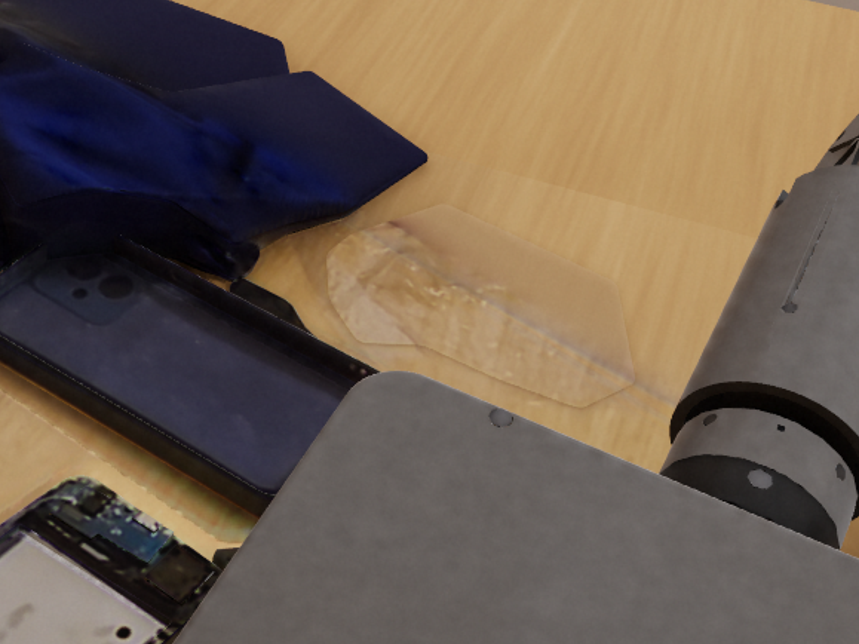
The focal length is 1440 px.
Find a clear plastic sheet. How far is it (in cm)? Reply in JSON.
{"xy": [522, 310], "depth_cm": 59.1}
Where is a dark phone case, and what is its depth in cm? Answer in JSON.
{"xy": [147, 374], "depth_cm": 53.5}
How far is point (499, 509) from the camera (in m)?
0.30
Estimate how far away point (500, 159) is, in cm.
69.9
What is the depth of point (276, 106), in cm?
65.3
